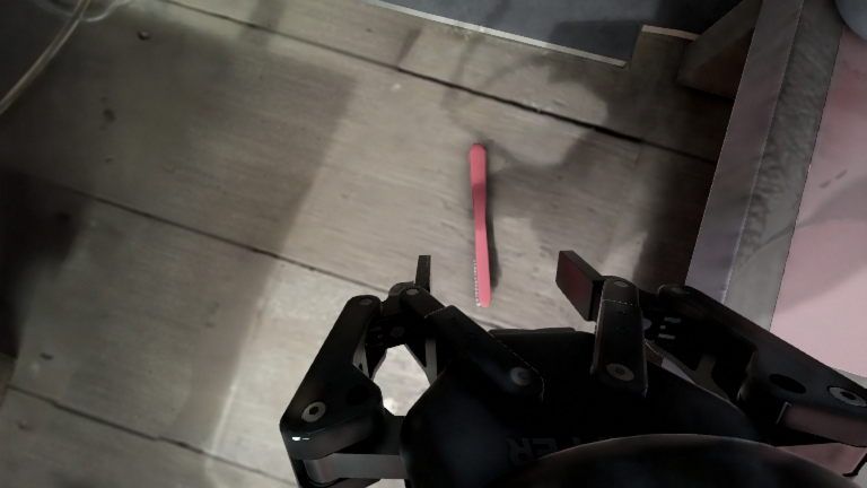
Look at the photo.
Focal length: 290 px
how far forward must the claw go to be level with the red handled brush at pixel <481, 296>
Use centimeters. 2.8 centimeters.
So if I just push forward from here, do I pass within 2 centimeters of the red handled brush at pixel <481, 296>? No.
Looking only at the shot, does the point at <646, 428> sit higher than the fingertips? No.
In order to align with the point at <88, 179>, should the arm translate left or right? Left.
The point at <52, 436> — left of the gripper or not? Yes.
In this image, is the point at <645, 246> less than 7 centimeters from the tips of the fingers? No.
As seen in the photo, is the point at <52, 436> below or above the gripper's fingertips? Below.
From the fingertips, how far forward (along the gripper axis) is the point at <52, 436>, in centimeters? 1.0 centimeters.
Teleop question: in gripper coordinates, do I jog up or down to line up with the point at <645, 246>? Down.
